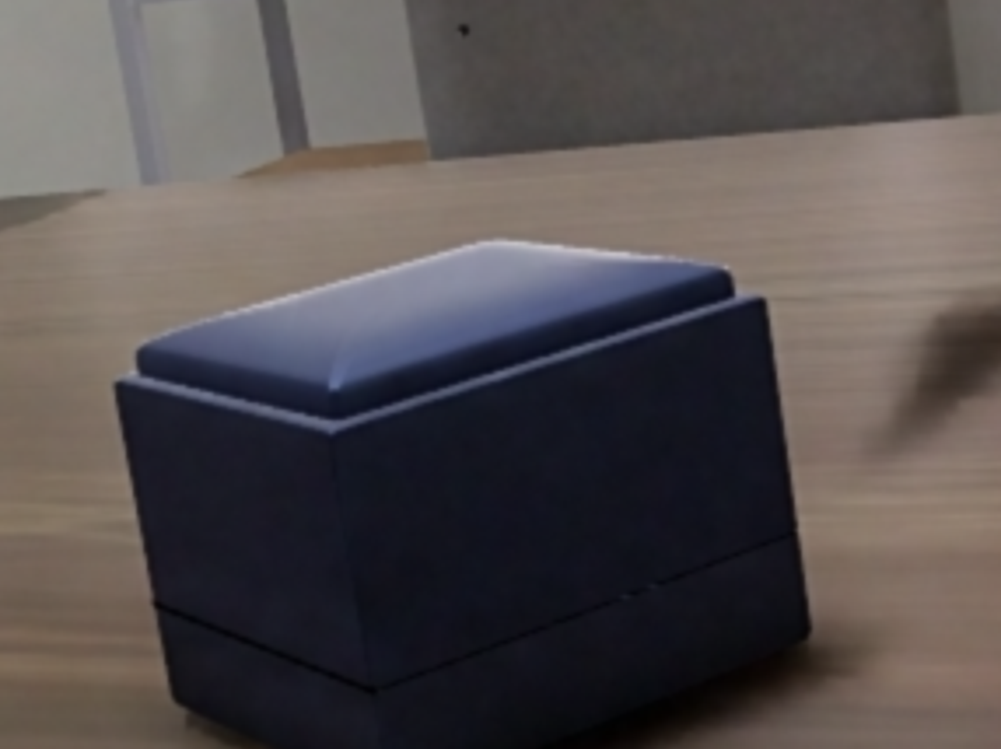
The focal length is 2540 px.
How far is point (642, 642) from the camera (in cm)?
31.9
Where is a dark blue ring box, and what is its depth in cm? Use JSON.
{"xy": [372, 484], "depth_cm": 29.6}
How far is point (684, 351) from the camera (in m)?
0.32
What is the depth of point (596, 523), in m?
0.31
